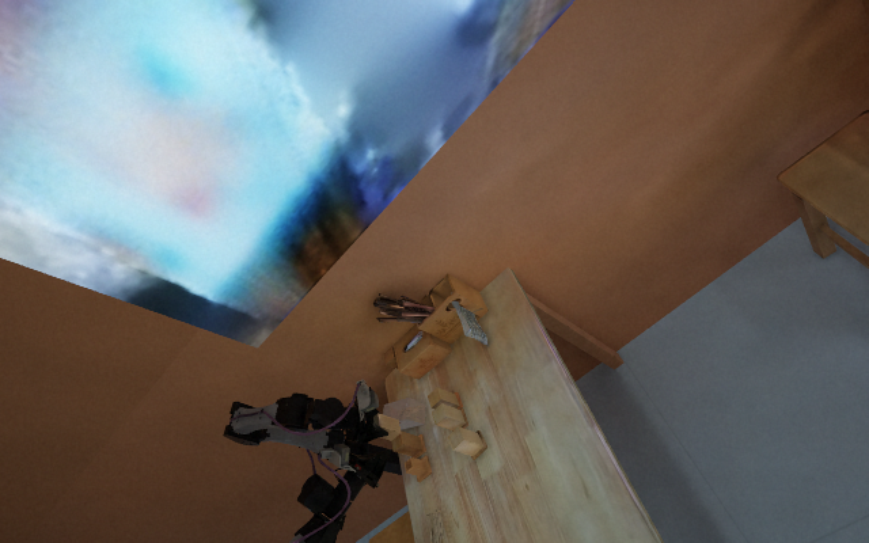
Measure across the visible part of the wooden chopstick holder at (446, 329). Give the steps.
Actual size ≈ 19.0 cm
Edge pixels: (427, 332), (471, 287)
Size in the image = √((471 - 427)² + (332 - 287)²) = 63 px
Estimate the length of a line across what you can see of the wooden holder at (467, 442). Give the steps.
Actual size ≈ 9.6 cm
Edge pixels: (448, 436), (483, 447)
Size in the image = √((483 - 448)² + (447 - 436)²) = 37 px
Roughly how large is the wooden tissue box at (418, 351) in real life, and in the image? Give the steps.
Actual size ≈ 14.2 cm
Edge pixels: (403, 335), (433, 367)
Size in the image = √((433 - 403)² + (367 - 335)²) = 44 px
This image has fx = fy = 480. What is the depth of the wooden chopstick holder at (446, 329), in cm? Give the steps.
Distance = focal length × actual size / size in the image = 480 × 19.0 / 63 = 144.8 cm
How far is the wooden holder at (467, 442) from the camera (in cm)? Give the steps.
Distance = focal length × actual size / size in the image = 480 × 9.6 / 37 = 124.5 cm
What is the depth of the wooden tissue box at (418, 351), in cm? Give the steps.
Distance = focal length × actual size / size in the image = 480 × 14.2 / 44 = 154.9 cm
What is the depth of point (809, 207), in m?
1.332
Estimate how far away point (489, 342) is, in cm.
138.0
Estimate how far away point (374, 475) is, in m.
1.228
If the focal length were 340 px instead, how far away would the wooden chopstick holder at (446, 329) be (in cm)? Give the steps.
Distance = focal length × actual size / size in the image = 340 × 19.0 / 63 = 102.5 cm
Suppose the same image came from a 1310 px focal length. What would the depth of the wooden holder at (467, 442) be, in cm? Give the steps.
Distance = focal length × actual size / size in the image = 1310 × 9.6 / 37 = 339.9 cm
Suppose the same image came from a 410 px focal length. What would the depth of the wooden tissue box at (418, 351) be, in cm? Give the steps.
Distance = focal length × actual size / size in the image = 410 × 14.2 / 44 = 132.3 cm
